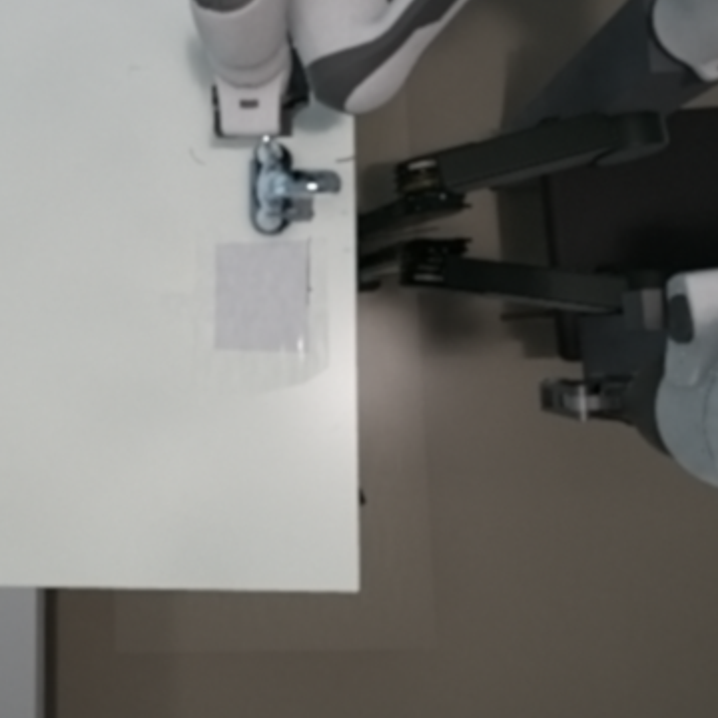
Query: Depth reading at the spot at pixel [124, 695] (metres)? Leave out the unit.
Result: 1.60
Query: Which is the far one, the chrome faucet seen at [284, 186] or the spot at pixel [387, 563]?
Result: spot at pixel [387, 563]
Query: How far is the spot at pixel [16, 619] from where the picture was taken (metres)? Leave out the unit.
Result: 1.26
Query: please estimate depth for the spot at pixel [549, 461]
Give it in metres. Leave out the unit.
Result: 1.64
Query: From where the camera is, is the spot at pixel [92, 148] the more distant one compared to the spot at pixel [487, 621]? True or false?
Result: false
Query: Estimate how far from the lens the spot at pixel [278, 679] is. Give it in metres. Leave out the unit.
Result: 1.62
